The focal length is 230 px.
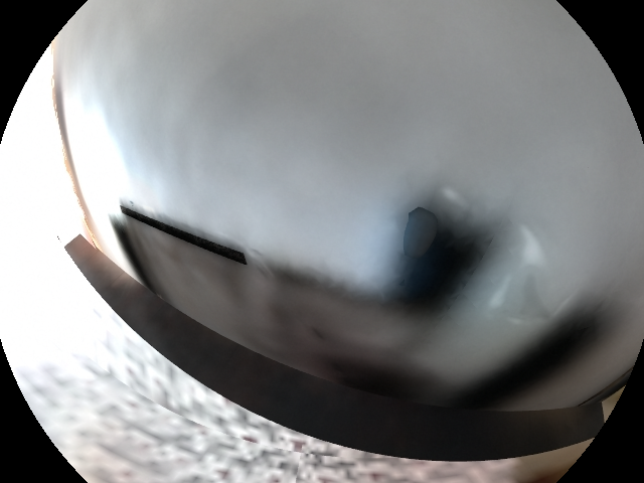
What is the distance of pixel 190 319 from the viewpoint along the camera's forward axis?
117.4cm

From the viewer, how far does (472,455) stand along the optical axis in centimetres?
61.0

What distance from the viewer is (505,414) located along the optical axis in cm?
74.7

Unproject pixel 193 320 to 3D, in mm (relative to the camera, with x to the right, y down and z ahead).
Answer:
(-759, 467, 1172)

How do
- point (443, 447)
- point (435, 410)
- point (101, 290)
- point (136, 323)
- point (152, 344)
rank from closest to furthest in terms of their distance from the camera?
point (443, 447)
point (435, 410)
point (152, 344)
point (136, 323)
point (101, 290)

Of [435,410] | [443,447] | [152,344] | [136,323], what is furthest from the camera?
[136,323]

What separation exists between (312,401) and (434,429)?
0.624 meters

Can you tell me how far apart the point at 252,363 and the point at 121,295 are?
1.121m

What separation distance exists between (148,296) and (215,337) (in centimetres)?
62.9

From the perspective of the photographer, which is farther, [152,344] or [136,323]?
[136,323]

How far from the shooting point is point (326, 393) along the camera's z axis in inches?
36.96

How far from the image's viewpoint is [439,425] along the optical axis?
0.782 metres

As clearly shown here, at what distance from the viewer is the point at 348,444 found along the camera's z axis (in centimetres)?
73.8

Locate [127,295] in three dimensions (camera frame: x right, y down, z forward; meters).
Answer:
(-1.379, 0.381, 1.203)

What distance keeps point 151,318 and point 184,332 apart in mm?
280

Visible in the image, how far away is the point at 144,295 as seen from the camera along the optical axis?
4.062 ft

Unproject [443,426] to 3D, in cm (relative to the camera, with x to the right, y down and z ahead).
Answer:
(59.8, 91.0, 77.4)

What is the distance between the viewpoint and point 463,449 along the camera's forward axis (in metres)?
0.650

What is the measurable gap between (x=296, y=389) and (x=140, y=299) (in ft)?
3.894

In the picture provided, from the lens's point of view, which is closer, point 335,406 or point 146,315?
point 335,406

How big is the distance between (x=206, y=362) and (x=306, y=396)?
0.538 meters

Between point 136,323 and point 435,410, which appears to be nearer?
point 435,410

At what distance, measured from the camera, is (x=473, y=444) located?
658 millimetres
